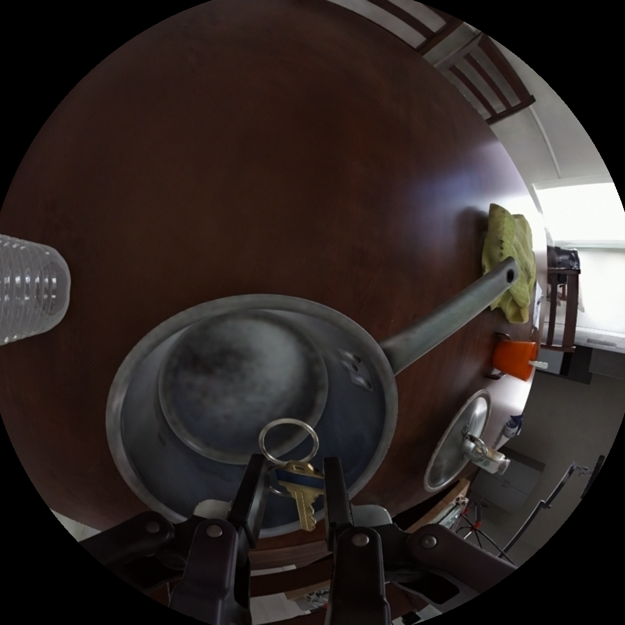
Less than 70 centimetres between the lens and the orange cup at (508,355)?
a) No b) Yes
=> b
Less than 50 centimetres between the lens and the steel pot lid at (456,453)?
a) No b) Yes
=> b
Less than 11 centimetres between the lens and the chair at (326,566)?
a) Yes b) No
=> b
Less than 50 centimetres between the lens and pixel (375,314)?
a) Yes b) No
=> a
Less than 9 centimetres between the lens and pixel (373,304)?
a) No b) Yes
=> a
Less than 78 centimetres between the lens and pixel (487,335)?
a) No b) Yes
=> b
